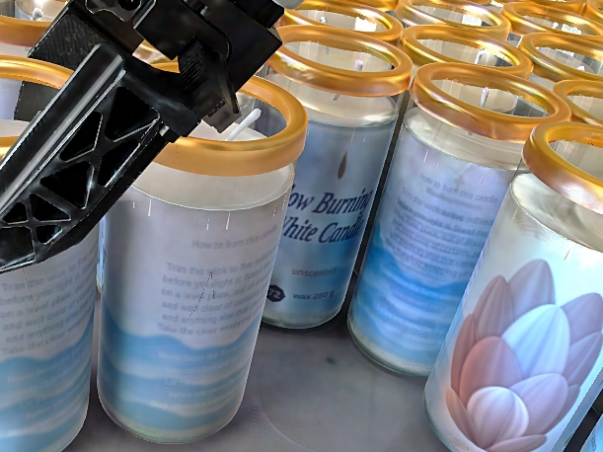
- distance camera the spot at (389, 33)
(Unit: meters)
- About 0.359 m.
- Does the spot at (87, 133) appear deeper in the image than the candle jar located at (179, 378)? Reply YES or NO.
- NO
- What's the depth of the spot at (8, 217) in this frame, in meters?
- Its depth is about 0.176 m.
- What is the distance between the camera and the spot at (180, 149), in meters?
- The camera is 0.205 m from the spot at (180, 149).
